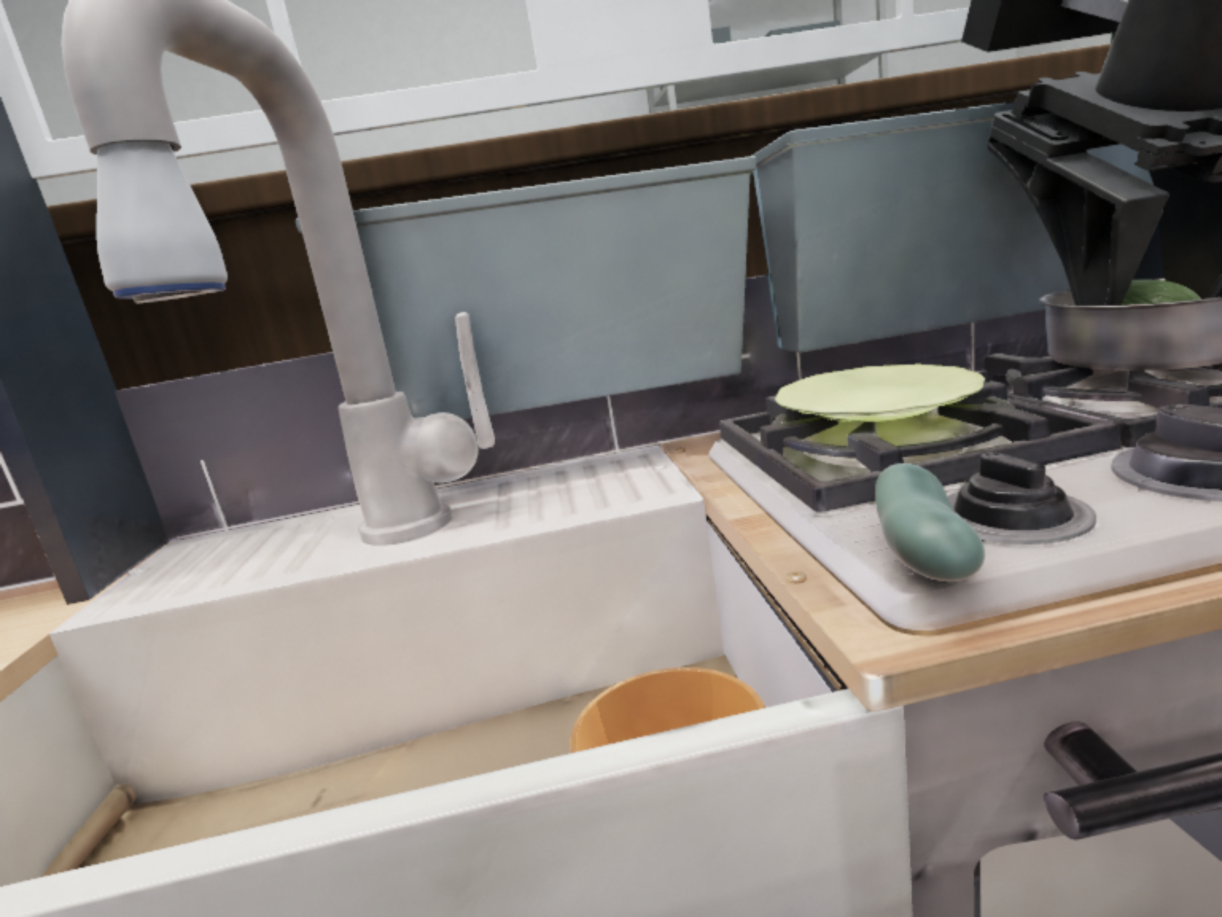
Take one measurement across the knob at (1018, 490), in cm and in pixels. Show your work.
Actual size ≈ 2.5 cm
Opposite edges: (1009, 529), (1026, 460)
Apparent size = sqrt((1026 - 1009)^2 + (529 - 460)^2) = 71 px
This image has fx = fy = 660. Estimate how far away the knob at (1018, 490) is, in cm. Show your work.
Depth = focal length * actual size / apparent size = 660 * 2.5 / 71 = 23.2 cm
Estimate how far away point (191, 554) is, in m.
0.393
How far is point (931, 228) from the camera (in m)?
0.391
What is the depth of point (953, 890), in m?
0.258
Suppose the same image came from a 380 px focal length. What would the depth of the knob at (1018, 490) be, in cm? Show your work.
Depth = focal length * actual size / apparent size = 380 * 2.5 / 71 = 13.4 cm
